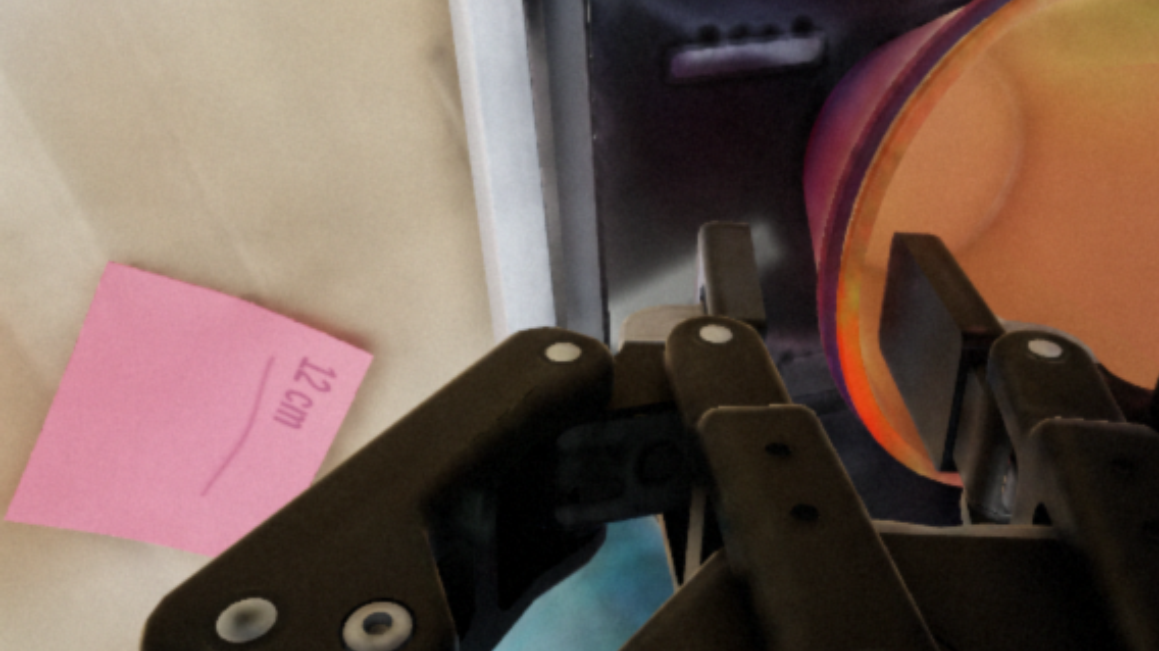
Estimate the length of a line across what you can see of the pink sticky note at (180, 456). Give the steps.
Physical span ~ 7.1 cm
Opposite edges: (146, 542), (243, 300)
Span in pixels = sqrt((243 - 146)**2 + (542 - 300)**2) = 261 px
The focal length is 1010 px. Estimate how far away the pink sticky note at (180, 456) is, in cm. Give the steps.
Distance = focal length * physical span / span in pixels = 1010 * 7.1 / 261 = 27.5 cm
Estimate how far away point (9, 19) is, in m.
0.22
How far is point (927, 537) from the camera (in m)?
0.09
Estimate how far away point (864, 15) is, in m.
0.24
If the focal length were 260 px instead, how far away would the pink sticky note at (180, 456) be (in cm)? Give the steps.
Distance = focal length * physical span / span in pixels = 260 * 7.1 / 261 = 7.1 cm
